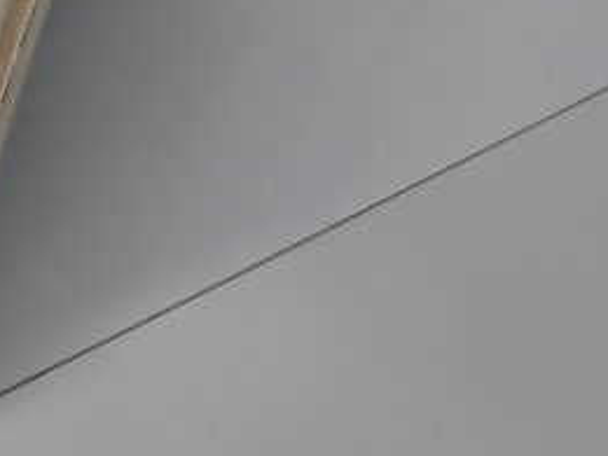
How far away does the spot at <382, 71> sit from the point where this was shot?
Looks like 36 inches.

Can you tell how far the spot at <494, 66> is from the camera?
Close to 36 inches.

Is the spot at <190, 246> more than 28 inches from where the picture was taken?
yes

